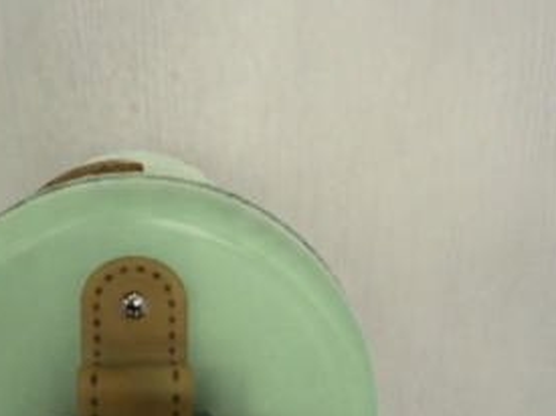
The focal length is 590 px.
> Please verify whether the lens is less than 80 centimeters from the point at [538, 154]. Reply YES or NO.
YES.
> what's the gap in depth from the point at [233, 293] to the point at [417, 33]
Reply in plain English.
I'd say 21.6 centimeters.
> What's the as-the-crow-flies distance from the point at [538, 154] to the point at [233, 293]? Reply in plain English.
28.3 centimeters or so.
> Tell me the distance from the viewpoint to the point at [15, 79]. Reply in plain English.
Approximately 28.6 centimeters.
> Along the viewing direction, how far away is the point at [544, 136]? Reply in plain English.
I'd estimate 35.8 centimeters.
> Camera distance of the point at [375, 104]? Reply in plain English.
33.3 centimeters from the camera.
